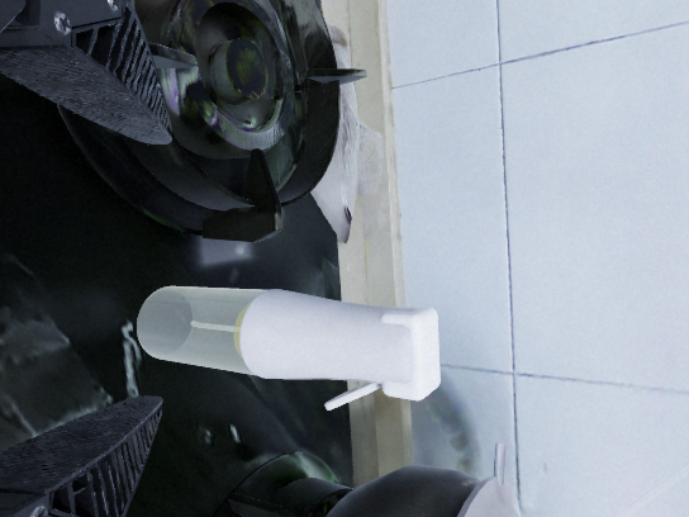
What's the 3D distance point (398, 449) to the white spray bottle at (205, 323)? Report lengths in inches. About 15.0in.
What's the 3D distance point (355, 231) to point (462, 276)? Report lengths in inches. About 5.1in.
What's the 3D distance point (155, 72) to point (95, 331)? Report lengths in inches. About 7.5in.
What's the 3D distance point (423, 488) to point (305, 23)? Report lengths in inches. About 14.6in.
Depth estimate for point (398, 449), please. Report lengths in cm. About 57.2cm.
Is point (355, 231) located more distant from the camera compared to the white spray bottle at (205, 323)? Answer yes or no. Yes.
